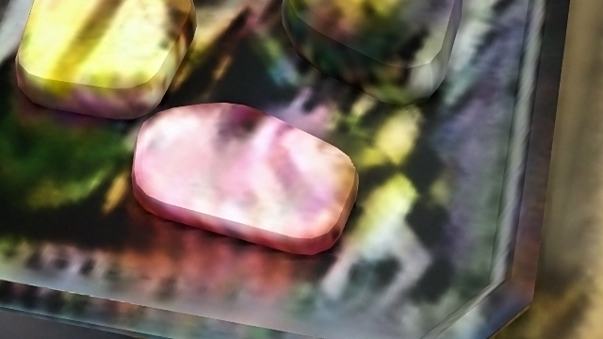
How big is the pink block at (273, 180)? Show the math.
Actual size ~ 10.8 cm
Opposite edges: (134, 142), (354, 202)
Apparent size = sqrt((354 - 134)**2 + (202 - 142)**2) = 228 px
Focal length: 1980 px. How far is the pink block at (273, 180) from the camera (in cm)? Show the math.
Depth = focal length * actual size / apparent size = 1980 * 10.8 / 228 = 93.8 cm
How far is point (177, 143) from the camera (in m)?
0.919
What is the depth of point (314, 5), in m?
0.962
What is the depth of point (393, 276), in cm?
87.5
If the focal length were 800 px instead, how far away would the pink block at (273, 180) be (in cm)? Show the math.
Depth = focal length * actual size / apparent size = 800 * 10.8 / 228 = 37.9 cm
